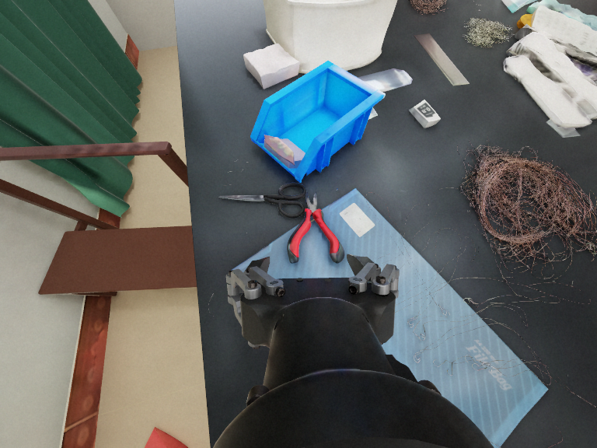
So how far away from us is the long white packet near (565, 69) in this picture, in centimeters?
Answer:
40.9
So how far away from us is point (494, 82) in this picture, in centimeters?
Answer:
43.4
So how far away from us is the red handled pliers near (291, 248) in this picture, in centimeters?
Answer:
27.5
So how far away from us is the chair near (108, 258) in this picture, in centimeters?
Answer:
75.8
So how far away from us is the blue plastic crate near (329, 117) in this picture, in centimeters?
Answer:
38.9
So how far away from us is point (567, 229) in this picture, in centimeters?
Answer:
29.9
